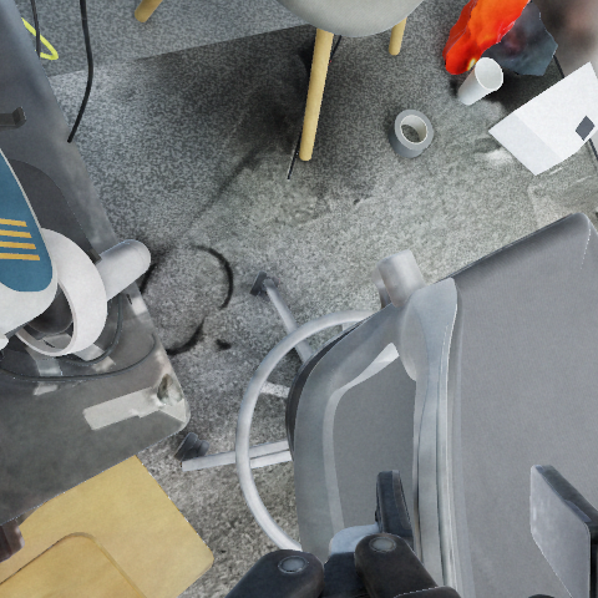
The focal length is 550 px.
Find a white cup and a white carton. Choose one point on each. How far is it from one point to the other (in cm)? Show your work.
White cup: at (488, 70), depth ≈ 151.4 cm
White carton: at (561, 136), depth ≈ 152.3 cm
Gap in the image plane ≈ 27.0 cm
Depth gap = 152.3 − 151.4 = 0.9 cm
Distance = √(gap in the image plane² + depth gap²) = √(27.0² + 0.9²) = 27.0 cm
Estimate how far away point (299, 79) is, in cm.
142.8
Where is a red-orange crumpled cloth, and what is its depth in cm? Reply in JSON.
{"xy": [461, 50], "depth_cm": 152.0}
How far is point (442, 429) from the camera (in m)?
0.155
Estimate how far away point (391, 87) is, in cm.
151.4
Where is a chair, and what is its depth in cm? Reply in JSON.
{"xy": [345, 20], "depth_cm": 95.4}
